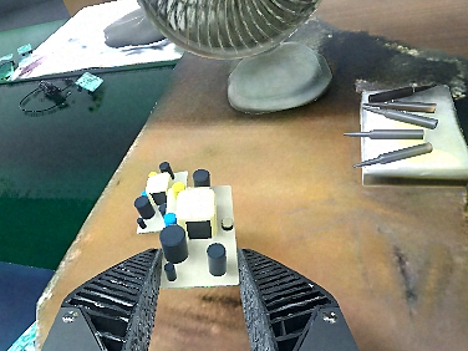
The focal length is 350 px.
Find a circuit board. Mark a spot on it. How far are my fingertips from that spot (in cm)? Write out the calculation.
Where the fingertips would meet: pixel (199, 253), depth ≈ 16.6 cm
Circuit board: pixel (193, 252), depth ≈ 16.1 cm
Ahead = object depth − fingertip depth = 16.1 − 16.6 = -0.5 cm
Right of the fingertips ≈ -0.3 cm
Down from the fingertips ≈ -0.2 cm
Straight-line distance = √(ahead² + right² + down²) = √((-0.5)² + (-0.3)² + (-0.2)²) = 0.6 cm
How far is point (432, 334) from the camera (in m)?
0.161
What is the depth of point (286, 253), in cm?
21.1
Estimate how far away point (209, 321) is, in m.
0.194
